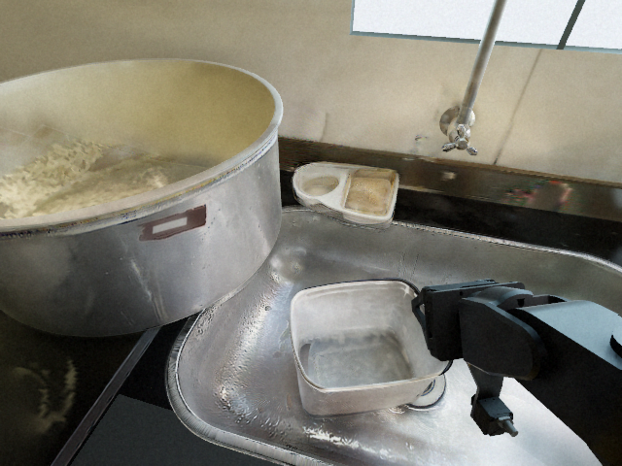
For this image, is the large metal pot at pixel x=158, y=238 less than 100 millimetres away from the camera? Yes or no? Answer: No.
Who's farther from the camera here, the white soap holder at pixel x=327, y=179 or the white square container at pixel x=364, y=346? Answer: white soap holder
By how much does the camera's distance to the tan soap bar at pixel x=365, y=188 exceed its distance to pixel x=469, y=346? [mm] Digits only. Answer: 284
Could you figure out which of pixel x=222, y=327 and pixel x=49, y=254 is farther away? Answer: pixel x=222, y=327
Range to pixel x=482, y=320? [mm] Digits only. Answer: 270
